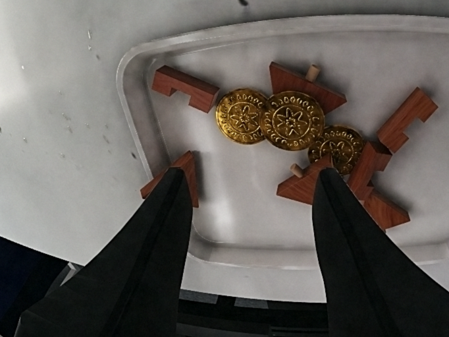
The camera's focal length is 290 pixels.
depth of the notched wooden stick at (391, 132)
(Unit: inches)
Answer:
about 5.5 in
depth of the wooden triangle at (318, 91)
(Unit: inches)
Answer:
about 5.5 in
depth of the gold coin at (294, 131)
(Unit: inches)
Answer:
about 6.0 in
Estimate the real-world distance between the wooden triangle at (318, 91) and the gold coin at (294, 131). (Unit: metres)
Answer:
about 0.025 m
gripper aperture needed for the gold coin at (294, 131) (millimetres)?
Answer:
about 34 mm
